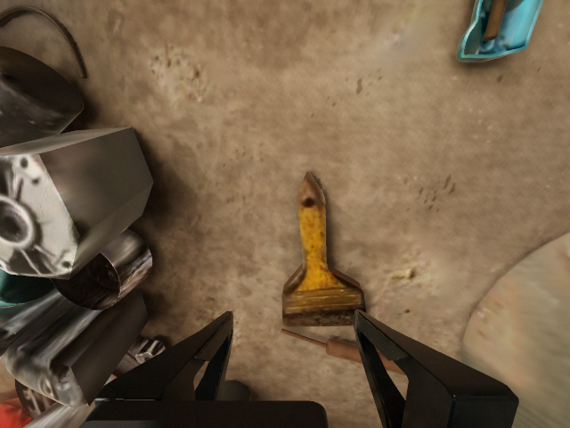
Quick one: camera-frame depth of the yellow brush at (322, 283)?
24 centimetres.

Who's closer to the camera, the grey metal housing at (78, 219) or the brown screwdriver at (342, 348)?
The grey metal housing.

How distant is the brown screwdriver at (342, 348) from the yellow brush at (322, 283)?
9 centimetres.

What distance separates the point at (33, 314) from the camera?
23 centimetres.

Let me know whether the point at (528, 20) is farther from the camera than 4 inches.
Yes.

